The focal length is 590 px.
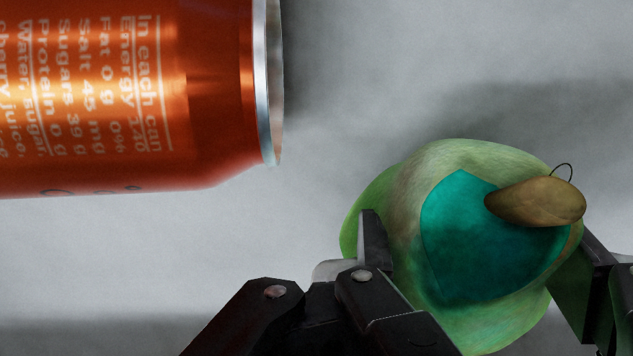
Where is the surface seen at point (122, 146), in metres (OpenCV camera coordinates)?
(-0.043, -0.007, 0.131)

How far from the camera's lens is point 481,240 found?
0.132 metres

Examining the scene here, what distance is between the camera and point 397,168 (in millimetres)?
162

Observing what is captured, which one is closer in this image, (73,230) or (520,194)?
(520,194)

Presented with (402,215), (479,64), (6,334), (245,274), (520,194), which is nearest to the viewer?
(520,194)

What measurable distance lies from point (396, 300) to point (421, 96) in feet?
0.323

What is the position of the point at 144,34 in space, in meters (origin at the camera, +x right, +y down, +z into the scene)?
(-0.036, -0.030, 0.123)

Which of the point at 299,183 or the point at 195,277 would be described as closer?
the point at 299,183

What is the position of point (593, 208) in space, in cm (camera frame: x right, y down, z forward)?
(10.7, 1.2, 22.4)

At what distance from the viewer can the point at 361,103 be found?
19.8 cm

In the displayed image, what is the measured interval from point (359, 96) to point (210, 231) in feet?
0.267

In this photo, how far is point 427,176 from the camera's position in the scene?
0.453ft

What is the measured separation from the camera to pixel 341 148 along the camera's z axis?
20.8 centimetres

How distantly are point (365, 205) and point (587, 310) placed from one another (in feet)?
0.215

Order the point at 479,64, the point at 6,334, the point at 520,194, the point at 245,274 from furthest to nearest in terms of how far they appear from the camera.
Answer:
1. the point at 6,334
2. the point at 245,274
3. the point at 479,64
4. the point at 520,194

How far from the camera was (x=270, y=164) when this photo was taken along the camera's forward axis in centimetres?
15.0

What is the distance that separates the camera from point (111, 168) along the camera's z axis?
13.6 centimetres

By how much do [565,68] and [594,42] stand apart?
0.038 ft

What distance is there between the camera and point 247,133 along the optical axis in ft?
0.449

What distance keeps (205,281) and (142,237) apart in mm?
33

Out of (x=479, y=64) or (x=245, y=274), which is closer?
(x=479, y=64)

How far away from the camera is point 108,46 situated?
0.404ft

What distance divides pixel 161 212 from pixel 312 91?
0.255ft
